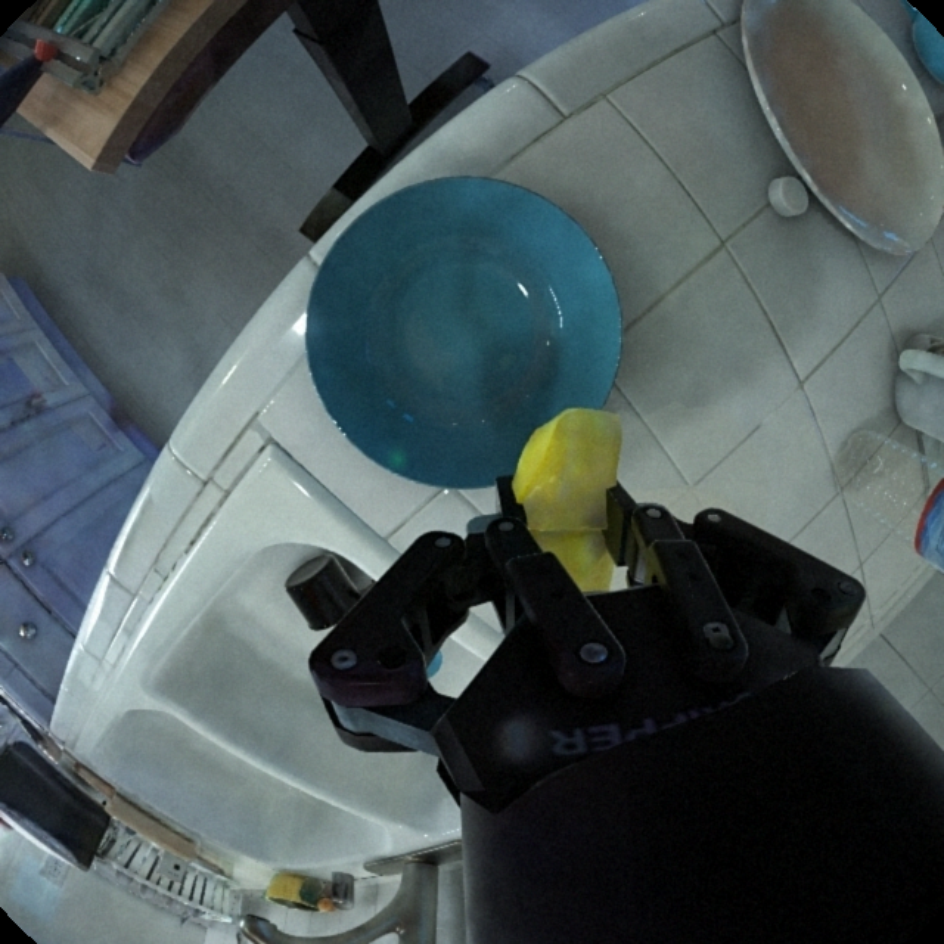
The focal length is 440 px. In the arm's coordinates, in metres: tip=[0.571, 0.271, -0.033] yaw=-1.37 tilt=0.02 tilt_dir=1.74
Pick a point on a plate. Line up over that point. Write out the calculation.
Plate: pixel (860, 173)
Spot straight below the gripper: (533, 455)
Offset right in the image ≈ 0.256 m
Offset up in the image ≈ 0.193 m
Image right, in the arm's axes = (cos(yaw), sin(yaw)) = (cos(-1.37), sin(-1.37)) = (0.199, -0.980)
Image up, in the arm's axes = (-sin(yaw), cos(yaw)) = (0.980, 0.199)
Move = offset right · image right + offset up · image up = 0.256 · (0.199, -0.980) + 0.193 · (0.980, 0.199) = (0.240, -0.212) m
New position = tip + move = (0.571, 0.271) + (0.240, -0.212) = (0.811, 0.059) m
Distance to move = √(0.240² + (-0.212)²) = 0.320 m
Already lined up (within 0.02 m)? 0.320 ≥ 0.02, so no
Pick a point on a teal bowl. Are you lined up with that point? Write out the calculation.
Teal bowl: pixel (452, 276)
Spot straight below the gripper: (533, 455)
Offset right in the image ≈ -0.036 m
Offset up in the image ≈ 0.089 m
Image right, in the arm's axes = (cos(yaw), sin(yaw)) = (cos(-1.37), sin(-1.37)) = (0.199, -0.980)
Image up, in the arm's axes = (-sin(yaw), cos(yaw)) = (0.980, 0.199)
Move = offset right · image right + offset up · image up = -0.036 · (0.199, -0.980) + 0.089 · (0.980, 0.199) = (0.080, 0.053) m
New position = tip + move = (0.571, 0.271) + (0.080, 0.053) = (0.651, 0.324) m
Distance to move = √(0.080² + 0.053²) = 0.096 m
Lined up (within 0.02 m)? 0.096 ≥ 0.02, so no
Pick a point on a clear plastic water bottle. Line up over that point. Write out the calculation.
Clear plastic water bottle: pixel (900, 478)
Spot straight below the gripper: (533, 455)
Offset right in the image ≈ 0.250 m
Offset up in the image ≈ -0.015 m
Image right, in the arm's axes = (cos(yaw), sin(yaw)) = (cos(-1.37), sin(-1.37)) = (0.199, -0.980)
Image up, in the arm's axes = (-sin(yaw), cos(yaw)) = (0.980, 0.199)
Move = offset right · image right + offset up · image up = 0.250 · (0.199, -0.980) + (-0.015) · (0.980, 0.199) = (0.035, -0.248) m
New position = tip + move = (0.571, 0.271) + (0.035, -0.248) = (0.606, 0.023) m
Distance to move = √(0.035² + (-0.248)²) = 0.250 m
Already lined up (within 0.02 m)? 0.250 ≥ 0.02, so no
